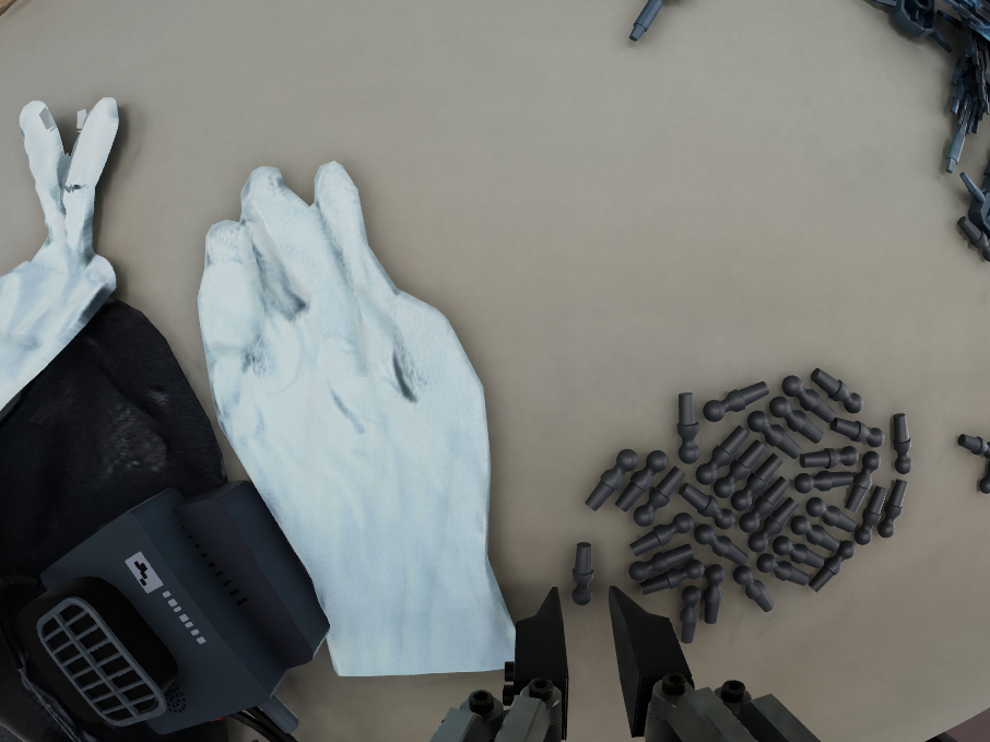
Cam view up-or-down from the tool axis for the point at 125,304 = up
lateral correction for the point at 125,304 = left
remaining fingertip advance to the point at 125,304 (m) = 0.008
